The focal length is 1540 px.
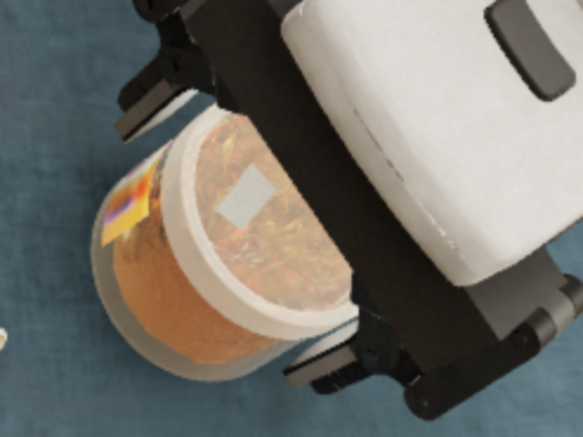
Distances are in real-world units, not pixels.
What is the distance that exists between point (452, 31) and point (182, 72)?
157 millimetres

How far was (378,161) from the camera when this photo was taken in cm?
29.4

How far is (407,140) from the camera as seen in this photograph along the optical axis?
28.9 cm

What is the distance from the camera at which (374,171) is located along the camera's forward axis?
0.297 metres

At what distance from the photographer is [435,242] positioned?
11.67 inches

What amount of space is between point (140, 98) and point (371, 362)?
0.106 m

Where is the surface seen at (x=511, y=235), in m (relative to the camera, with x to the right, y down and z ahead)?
(0.040, 0.003, 0.290)

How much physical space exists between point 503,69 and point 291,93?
4.5 cm

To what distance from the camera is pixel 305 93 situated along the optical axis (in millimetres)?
314

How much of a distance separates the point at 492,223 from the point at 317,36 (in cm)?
4.7

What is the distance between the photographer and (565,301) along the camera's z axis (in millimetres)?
406

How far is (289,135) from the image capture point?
32.3 centimetres

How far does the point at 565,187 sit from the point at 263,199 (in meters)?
0.211

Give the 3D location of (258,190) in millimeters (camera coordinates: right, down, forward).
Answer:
(-11, -9, 499)

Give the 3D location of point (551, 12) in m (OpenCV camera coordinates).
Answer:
(0.049, -0.038, 0.301)

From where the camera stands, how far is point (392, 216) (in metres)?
0.314

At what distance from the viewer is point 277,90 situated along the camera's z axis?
0.319m

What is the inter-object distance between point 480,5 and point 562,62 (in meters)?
0.019
